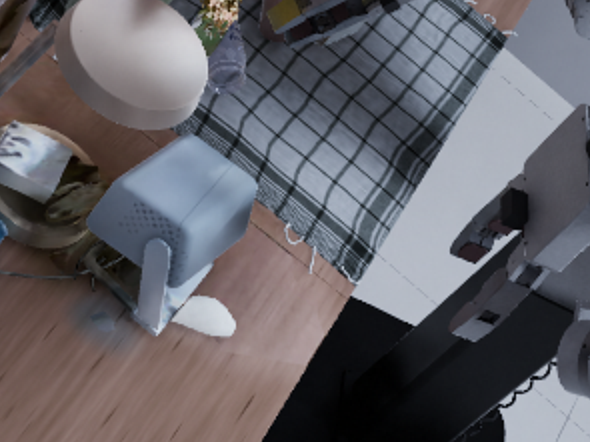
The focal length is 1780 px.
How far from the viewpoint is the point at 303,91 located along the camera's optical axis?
275.0cm

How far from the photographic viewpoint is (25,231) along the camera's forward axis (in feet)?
7.449

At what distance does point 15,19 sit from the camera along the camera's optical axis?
2310 mm

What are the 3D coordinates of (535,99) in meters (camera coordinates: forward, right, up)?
(4.372, 0.590, 0.300)

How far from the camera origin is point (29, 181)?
227.6 cm

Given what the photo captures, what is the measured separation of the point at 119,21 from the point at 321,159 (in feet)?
1.911

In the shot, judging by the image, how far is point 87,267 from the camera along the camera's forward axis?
7.630ft

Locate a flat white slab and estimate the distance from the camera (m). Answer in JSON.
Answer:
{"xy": [209, 309], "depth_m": 2.324}

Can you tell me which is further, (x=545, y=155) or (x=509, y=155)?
(x=509, y=155)

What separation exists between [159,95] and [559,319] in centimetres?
86.4

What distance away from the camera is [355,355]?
3.174 metres

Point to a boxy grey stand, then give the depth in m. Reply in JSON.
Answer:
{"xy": [207, 215], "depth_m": 2.235}

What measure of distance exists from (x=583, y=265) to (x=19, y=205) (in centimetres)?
86.2

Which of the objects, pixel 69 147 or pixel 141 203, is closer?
pixel 141 203

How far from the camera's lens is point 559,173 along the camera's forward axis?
6.495ft

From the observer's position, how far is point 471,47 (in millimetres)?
3045

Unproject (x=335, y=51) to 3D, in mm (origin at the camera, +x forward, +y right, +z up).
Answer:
(2847, 64, 273)

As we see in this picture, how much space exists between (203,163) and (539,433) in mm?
1639

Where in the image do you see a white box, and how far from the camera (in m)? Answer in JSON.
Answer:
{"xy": [21, 147], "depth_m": 2.298}

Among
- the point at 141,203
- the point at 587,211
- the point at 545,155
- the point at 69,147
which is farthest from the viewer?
the point at 69,147

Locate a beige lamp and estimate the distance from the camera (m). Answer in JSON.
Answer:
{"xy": [135, 53], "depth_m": 2.169}
